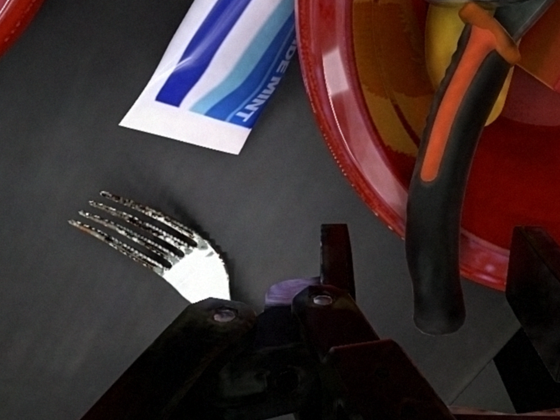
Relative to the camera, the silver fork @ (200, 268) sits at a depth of 9.9in.
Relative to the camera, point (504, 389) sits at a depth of 45.4in.
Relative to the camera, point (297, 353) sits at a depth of 4.7in.
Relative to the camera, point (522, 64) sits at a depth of 7.7in.
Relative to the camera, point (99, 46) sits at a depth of 8.8in.
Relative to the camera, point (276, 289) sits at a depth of 5.4in.
